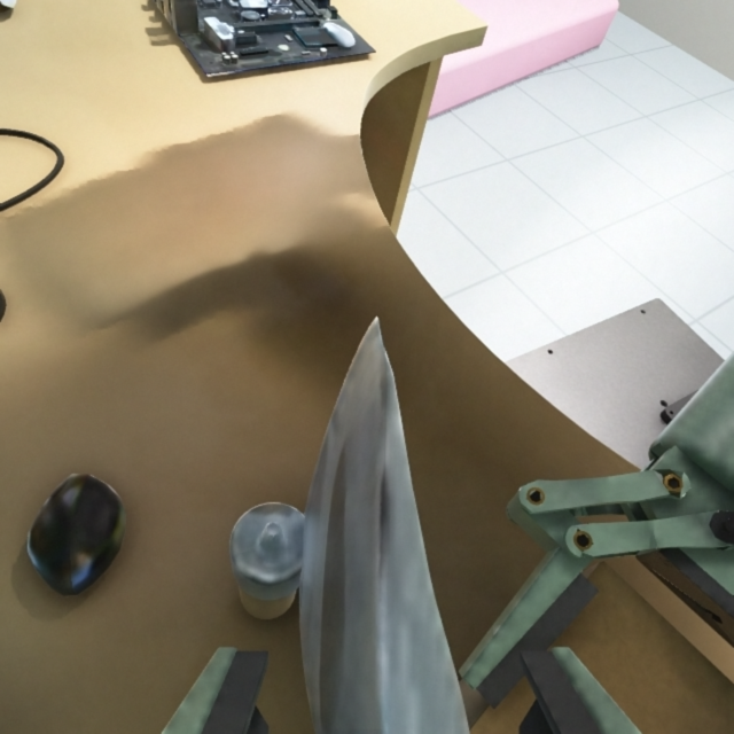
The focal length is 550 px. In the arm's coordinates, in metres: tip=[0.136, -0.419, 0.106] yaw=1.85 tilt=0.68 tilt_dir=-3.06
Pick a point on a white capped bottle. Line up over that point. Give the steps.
White capped bottle: at (273, 544)
Spot straight below the gripper: (337, 715)
Gap right in the picture ≈ -0.032 m
Gap up in the picture ≈ 0.045 m
Picture right, in the arm's axes = (cos(yaw), sin(yaw)) = (cos(1.85), sin(1.85)) = (-0.276, 0.961)
Picture up, in the arm's axes = (-sin(yaw), cos(yaw)) = (-0.961, -0.276)
Move = gap right * picture right + gap up * picture up = -0.032 * (-0.276, 0.961) + 0.045 * (-0.961, -0.276) = (-0.034, -0.043) m
New position = tip + move = (0.136, -0.419) + (-0.034, -0.043) = (0.102, -0.462) m
Distance to move = sqrt((-0.034)^2 + (-0.043)^2) = 0.055 m
Lined up before moving (within 0.02 m)? 0.055 >= 0.02, so no
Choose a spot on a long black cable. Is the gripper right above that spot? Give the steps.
Long black cable: at (44, 185)
Spot straight below the gripper: (337, 715)
Gap right in the picture ≈ -0.214 m
Gap up in the picture ≈ 0.307 m
Picture right, in the arm's axes = (cos(yaw), sin(yaw)) = (cos(1.85), sin(1.85)) = (-0.276, 0.961)
Picture up, in the arm's axes = (-sin(yaw), cos(yaw)) = (-0.961, -0.276)
Move = gap right * picture right + gap up * picture up = -0.214 * (-0.276, 0.961) + 0.307 * (-0.961, -0.276) = (-0.236, -0.290) m
New position = tip + move = (0.136, -0.419) + (-0.236, -0.290) = (-0.100, -0.709) m
Distance to move = sqrt((-0.236)^2 + (-0.290)^2) = 0.374 m
Lined up (within 0.02 m)? 0.374 >= 0.02, so no
